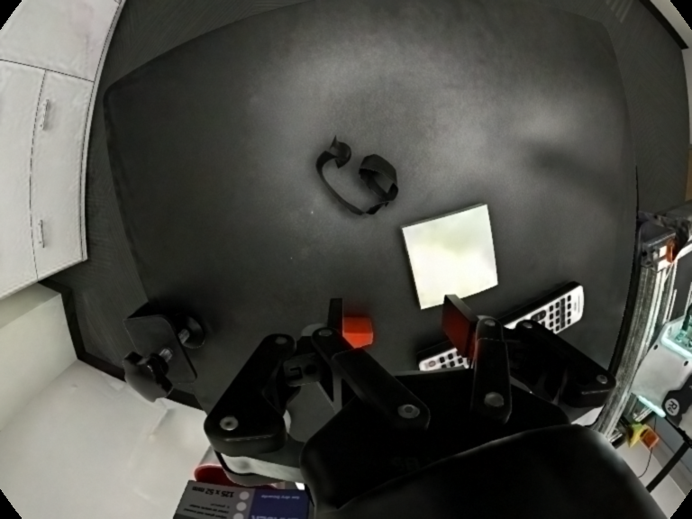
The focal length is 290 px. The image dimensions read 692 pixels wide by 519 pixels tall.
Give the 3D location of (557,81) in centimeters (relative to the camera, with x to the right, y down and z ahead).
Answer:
(21.2, -17.9, 19.2)

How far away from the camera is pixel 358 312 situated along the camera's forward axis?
0.850 feet

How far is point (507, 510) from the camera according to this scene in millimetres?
23

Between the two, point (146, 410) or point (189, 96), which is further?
point (146, 410)

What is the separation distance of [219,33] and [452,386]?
0.30 m

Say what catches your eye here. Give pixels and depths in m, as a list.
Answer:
- black clamp [153, 370]: 0.176 m

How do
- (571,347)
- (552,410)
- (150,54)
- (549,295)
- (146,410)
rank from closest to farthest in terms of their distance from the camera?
1. (552,410)
2. (571,347)
3. (549,295)
4. (150,54)
5. (146,410)

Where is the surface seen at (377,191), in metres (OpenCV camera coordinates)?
(0.025, -0.054, 0.220)

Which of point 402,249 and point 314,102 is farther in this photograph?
point 402,249

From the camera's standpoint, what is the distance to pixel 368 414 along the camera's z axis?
0.07 meters

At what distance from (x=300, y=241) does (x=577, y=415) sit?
0.22 m

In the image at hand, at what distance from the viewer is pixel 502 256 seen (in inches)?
9.63

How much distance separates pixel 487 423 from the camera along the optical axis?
0.06 meters

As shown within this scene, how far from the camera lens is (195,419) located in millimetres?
1159

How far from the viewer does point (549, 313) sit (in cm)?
24.1

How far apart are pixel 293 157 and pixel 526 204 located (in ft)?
0.71

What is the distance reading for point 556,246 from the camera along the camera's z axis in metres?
0.24

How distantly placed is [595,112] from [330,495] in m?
0.38
